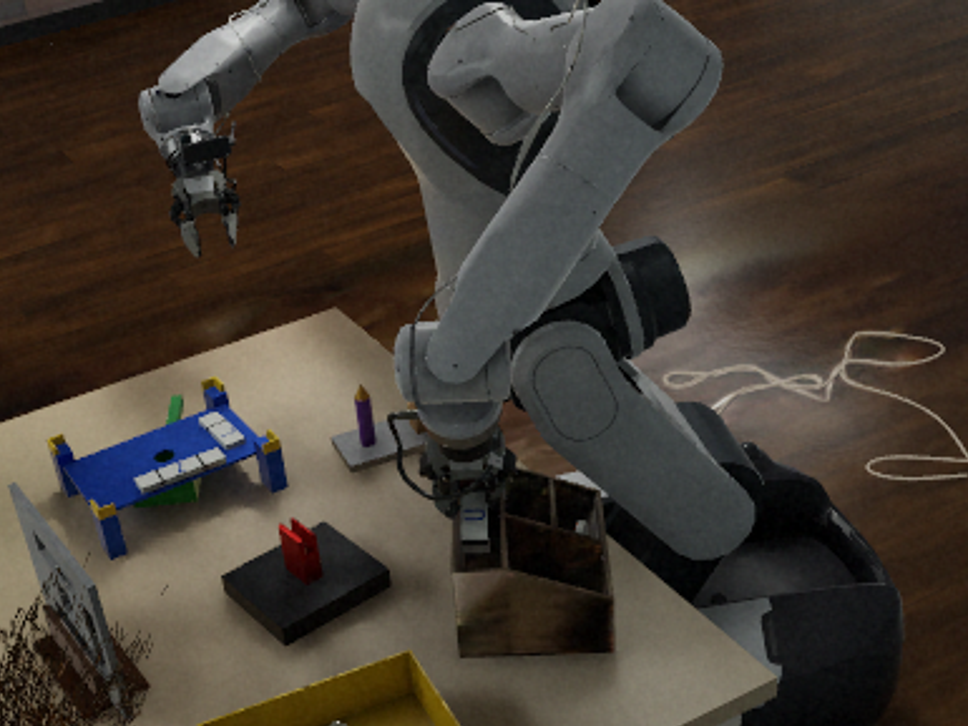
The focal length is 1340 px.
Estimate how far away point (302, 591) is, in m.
1.526
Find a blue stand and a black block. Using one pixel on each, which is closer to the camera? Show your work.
Blue stand: at (74, 476), depth ≈ 174.9 cm
Black block: at (323, 563), depth ≈ 156.3 cm
Comparison: 156.3 < 174.9
Answer: black block
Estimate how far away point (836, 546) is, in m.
2.263
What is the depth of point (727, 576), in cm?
228.3
